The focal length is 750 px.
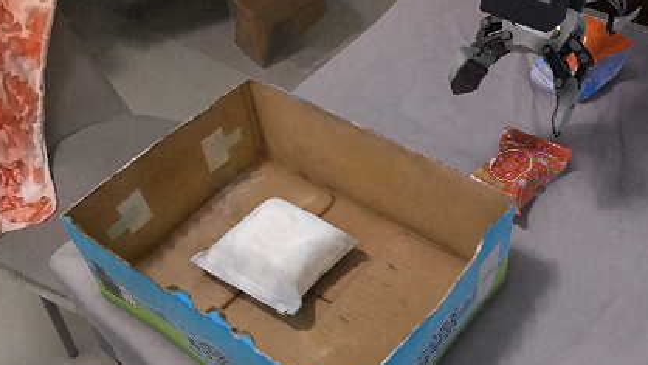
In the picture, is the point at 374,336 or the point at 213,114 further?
the point at 213,114

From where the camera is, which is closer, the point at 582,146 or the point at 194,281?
the point at 194,281

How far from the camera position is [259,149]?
35.37 inches

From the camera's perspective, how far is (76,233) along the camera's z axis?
0.704 m

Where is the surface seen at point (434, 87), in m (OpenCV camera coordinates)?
(0.143, -0.122, 0.960)

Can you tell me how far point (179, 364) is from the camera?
73.9 cm

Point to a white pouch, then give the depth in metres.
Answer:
[307,244], 0.734 metres

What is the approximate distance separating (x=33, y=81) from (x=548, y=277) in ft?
3.321

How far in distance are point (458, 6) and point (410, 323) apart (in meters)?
0.548

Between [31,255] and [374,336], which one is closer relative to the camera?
[374,336]

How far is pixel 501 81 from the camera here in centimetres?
95.5

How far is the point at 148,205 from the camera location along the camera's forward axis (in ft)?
2.604

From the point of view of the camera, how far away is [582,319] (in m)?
0.701

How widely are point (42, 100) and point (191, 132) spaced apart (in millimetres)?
699

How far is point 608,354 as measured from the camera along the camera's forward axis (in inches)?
26.45

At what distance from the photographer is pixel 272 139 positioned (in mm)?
871

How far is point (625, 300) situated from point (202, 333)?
40.4 centimetres

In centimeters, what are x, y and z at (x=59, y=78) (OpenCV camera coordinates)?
(-48.4, -19.0, 141.6)
